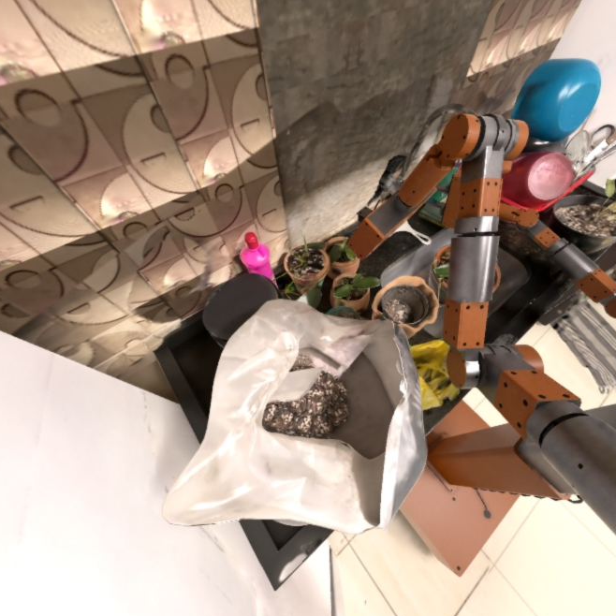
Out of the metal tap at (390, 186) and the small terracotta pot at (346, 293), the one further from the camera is the metal tap.
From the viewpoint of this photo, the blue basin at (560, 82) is 0.707 metres away.
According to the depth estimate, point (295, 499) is 0.321 metres from the camera.
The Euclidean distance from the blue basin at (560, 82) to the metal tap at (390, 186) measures 0.514 metres.
